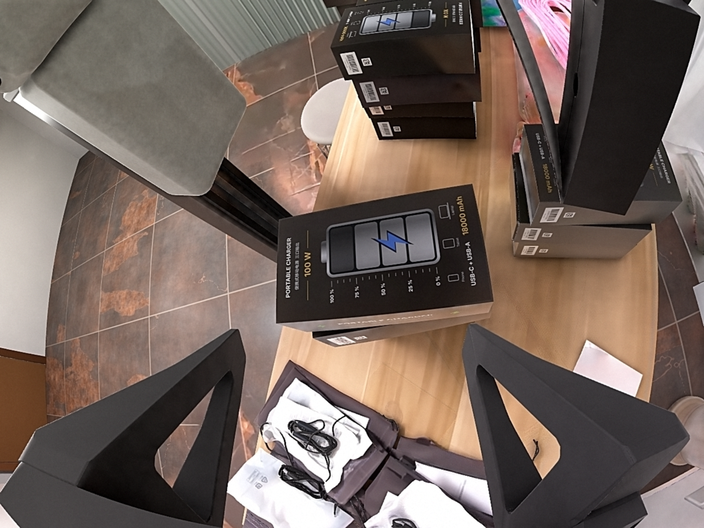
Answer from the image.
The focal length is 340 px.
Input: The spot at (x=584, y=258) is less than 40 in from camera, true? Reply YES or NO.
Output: YES
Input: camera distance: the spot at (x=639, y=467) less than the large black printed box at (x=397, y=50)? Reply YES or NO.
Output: YES
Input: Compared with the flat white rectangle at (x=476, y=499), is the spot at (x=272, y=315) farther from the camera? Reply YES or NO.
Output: YES
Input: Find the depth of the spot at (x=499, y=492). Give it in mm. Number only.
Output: 77
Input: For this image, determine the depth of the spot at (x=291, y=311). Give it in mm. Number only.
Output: 286
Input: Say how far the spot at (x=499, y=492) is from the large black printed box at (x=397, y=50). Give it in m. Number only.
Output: 0.441
